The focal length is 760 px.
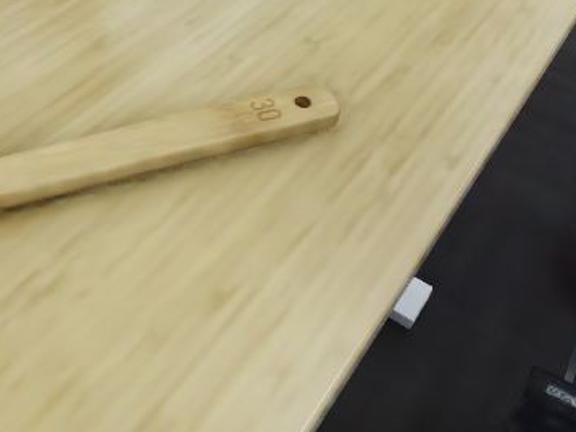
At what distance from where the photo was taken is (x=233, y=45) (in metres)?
0.373

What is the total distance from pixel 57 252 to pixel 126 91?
8.8 cm

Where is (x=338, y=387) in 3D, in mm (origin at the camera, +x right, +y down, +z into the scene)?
(18, 58, 271)

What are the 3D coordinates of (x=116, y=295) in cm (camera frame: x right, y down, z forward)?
(-5.9, 2.7, 28.2)

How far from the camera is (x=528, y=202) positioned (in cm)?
145.0

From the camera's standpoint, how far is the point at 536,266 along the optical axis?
1.355 meters

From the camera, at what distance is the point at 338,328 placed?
0.929 ft

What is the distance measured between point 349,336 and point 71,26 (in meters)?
0.202

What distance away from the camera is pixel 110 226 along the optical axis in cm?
30.0

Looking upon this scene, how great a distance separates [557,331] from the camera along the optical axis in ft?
4.184

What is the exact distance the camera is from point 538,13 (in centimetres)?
42.5

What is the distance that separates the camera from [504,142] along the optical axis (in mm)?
1548

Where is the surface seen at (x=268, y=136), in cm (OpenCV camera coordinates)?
(-0.8, -3.5, 32.9)

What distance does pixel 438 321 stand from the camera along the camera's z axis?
1.266 metres

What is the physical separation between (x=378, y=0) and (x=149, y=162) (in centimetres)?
17.7
